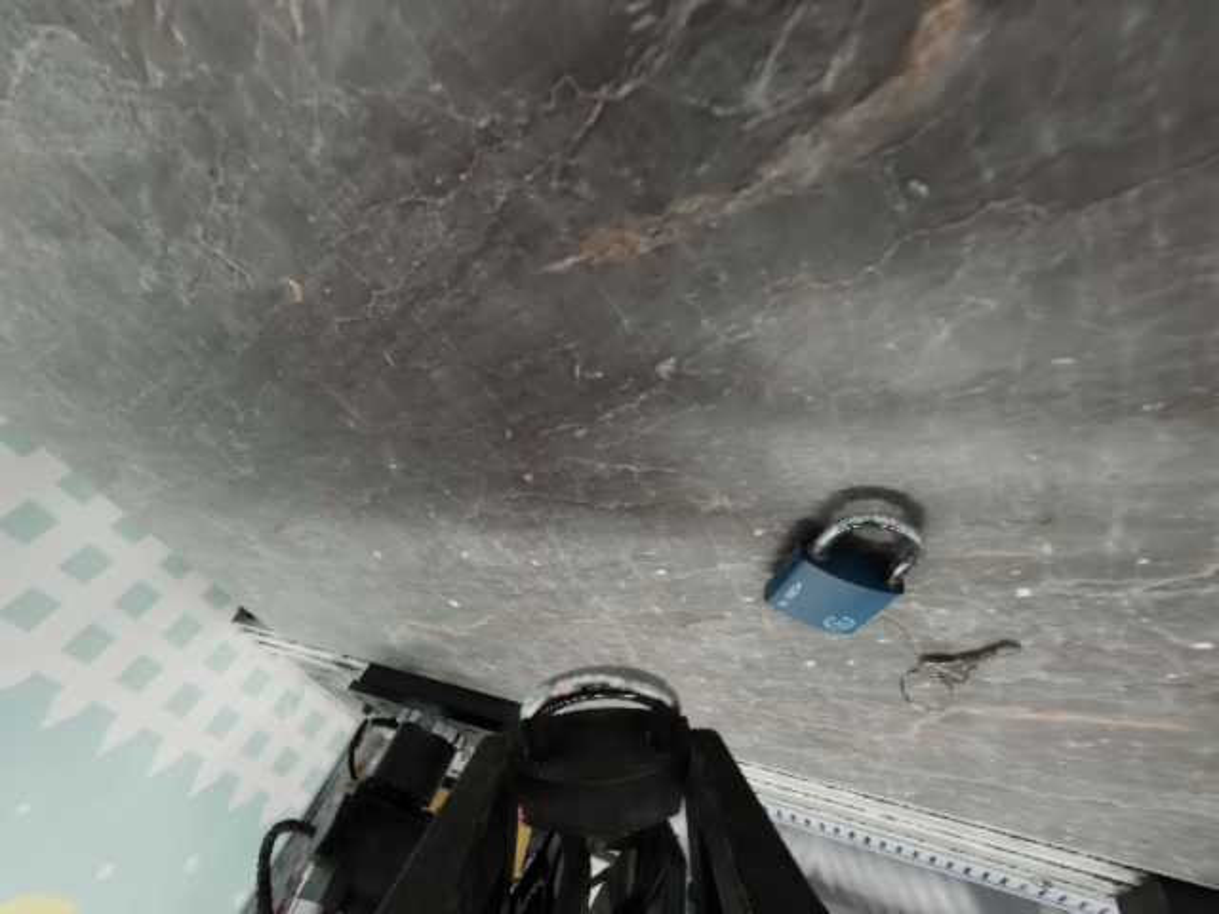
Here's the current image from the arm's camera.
In this photo, of the key located at (926, 669) and the black padlock located at (639, 787), the one closer to the camera is the black padlock.
The blue padlock located at (829, 598) sits 7.1 inches from the camera.
The width of the blue padlock located at (829, 598) is 1.4 inches.
